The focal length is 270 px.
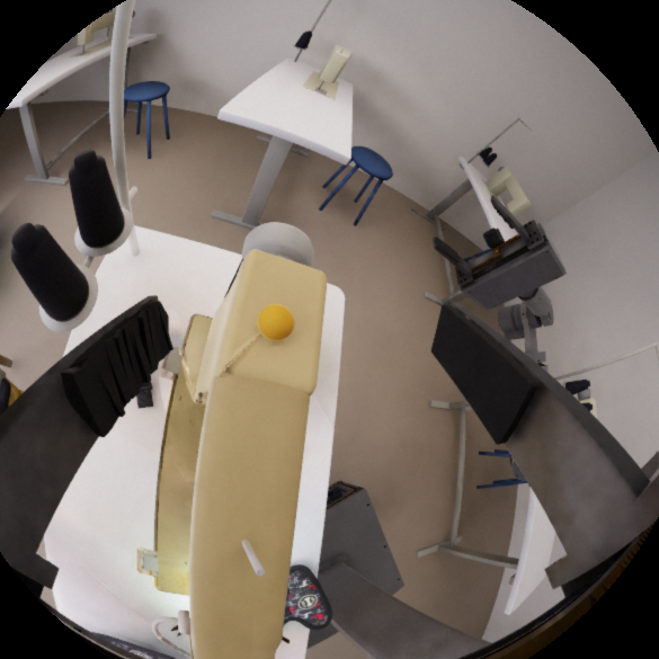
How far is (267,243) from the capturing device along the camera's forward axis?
0.244 meters

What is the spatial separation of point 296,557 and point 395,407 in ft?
3.827

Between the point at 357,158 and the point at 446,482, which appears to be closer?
the point at 357,158

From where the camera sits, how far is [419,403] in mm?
1505

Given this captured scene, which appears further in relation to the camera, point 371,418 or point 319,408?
point 371,418

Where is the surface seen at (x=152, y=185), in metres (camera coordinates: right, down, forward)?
(-1.021, -0.853, 1.151)

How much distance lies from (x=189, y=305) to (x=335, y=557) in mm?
822

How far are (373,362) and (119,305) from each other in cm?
126.8

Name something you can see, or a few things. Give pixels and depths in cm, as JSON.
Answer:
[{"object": "thread cone", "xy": [36, 261], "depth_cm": 11.3}, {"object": "yellow sewing machine", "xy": [208, 450], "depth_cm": 14.6}]

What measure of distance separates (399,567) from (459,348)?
173.7cm

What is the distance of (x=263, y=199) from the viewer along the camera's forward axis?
1.167 metres

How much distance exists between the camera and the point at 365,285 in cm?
160.7

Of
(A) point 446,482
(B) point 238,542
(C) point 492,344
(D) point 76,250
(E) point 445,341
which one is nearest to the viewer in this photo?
(C) point 492,344

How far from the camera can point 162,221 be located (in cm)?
112.6

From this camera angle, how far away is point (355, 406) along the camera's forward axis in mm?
1300

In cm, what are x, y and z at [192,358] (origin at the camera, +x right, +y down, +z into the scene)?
(-21.3, 4.5, 37.2)

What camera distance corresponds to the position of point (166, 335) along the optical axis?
8.0 cm

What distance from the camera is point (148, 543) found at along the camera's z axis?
9.27 inches
